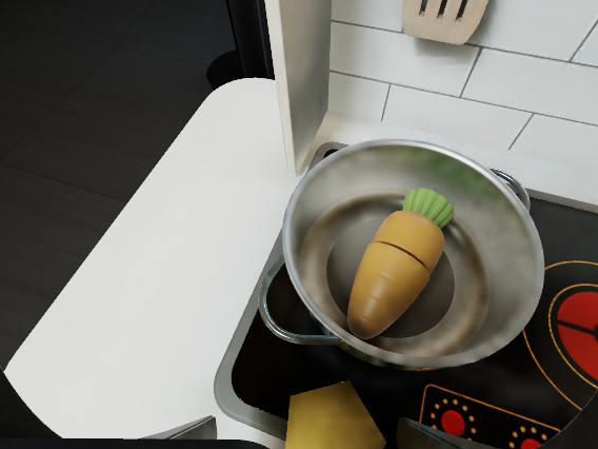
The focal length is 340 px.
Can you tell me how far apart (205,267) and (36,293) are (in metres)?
0.822

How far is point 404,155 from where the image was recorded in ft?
0.646

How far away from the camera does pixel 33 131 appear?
109.7 cm

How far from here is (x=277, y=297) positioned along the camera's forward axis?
7.99 inches

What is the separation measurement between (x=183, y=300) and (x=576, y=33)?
26.9cm

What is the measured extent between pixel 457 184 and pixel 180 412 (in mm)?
195

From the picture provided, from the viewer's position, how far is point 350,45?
0.765ft

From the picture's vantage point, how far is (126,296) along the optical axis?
212mm

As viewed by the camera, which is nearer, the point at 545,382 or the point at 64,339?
the point at 545,382

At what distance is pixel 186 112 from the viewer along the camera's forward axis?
111.1 centimetres

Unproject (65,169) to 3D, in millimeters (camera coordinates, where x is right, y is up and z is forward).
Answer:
(-668, 160, 1011)

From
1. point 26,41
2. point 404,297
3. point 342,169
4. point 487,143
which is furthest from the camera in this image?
point 26,41

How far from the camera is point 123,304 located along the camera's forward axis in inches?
8.26

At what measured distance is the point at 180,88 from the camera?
1175mm

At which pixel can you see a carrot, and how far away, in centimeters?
(384,287), 16.7 centimeters

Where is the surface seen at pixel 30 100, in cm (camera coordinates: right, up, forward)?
(-89.5, 41.4, 117.3)

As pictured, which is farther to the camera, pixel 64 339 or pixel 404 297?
pixel 64 339

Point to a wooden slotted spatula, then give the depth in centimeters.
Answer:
(456, 32), 18.0 centimeters

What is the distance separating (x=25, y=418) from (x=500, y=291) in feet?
0.627
